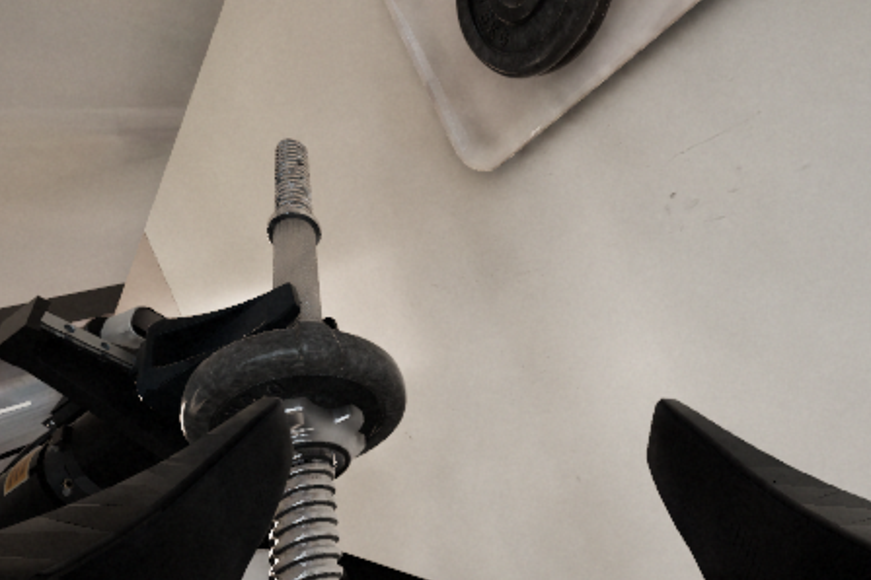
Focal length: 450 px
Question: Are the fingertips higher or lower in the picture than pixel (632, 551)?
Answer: higher

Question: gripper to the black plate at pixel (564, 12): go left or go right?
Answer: right

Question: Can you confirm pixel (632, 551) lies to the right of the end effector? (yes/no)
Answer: yes

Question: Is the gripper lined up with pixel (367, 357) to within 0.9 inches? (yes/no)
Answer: no

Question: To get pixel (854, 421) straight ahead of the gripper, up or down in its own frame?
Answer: down

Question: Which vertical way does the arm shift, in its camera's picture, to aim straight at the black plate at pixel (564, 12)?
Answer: up

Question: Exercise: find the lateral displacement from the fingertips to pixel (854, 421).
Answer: 7.9 inches right

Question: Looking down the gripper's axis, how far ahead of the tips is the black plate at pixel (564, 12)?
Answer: 6.8 inches

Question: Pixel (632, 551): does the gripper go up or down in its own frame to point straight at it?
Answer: down

